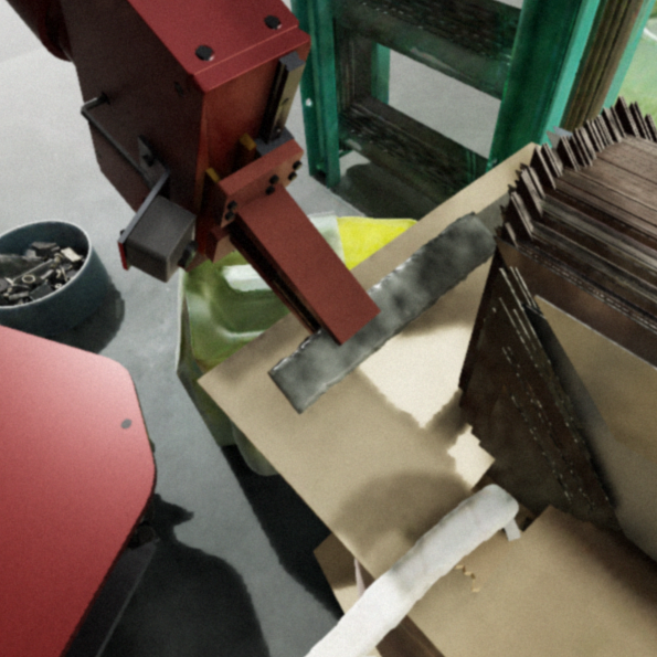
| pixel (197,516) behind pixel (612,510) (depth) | 59 cm |
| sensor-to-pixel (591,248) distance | 15 cm |
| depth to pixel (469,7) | 76 cm |
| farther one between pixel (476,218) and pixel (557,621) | pixel (476,218) |
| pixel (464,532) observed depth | 18 cm |
